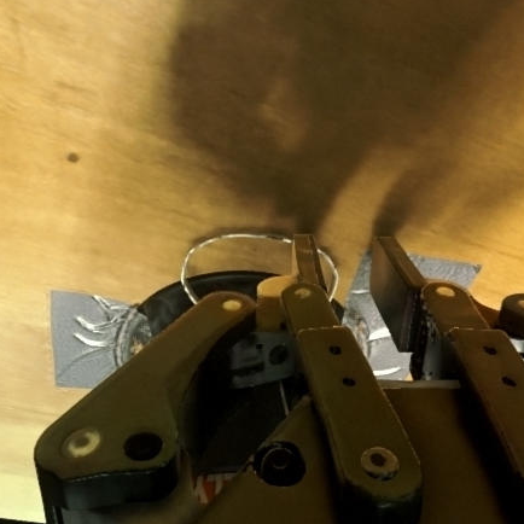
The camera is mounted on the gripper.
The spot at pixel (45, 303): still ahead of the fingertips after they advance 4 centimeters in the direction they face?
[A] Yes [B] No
[B] No
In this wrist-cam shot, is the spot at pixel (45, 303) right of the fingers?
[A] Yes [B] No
[B] No
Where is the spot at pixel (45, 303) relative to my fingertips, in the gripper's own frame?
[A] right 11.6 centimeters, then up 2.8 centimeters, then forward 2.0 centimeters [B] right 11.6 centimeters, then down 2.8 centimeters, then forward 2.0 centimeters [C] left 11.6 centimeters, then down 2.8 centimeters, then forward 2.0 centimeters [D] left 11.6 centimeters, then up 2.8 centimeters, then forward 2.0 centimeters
[C] left 11.6 centimeters, then down 2.8 centimeters, then forward 2.0 centimeters
